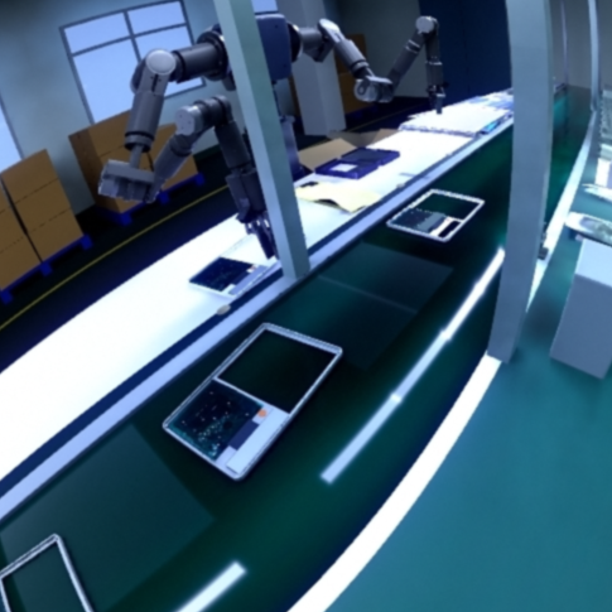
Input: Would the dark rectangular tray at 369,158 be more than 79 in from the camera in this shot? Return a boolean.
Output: false
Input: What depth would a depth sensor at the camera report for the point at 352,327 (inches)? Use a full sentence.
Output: Seen from the camera, the point at 352,327 lies at a depth of 25.9 in.
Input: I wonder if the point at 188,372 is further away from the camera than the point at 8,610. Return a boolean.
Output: true
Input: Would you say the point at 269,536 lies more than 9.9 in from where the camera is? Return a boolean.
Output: true
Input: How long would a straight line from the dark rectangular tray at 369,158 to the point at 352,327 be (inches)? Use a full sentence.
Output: The dark rectangular tray at 369,158 and the point at 352,327 sit about 35.7 in from each other.
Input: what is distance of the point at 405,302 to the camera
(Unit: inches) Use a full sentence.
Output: In camera coordinates, the point at 405,302 has a depth of 27.1 in.
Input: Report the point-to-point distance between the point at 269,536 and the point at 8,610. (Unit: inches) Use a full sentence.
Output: The distance of the point at 269,536 from the point at 8,610 is about 16.6 in.
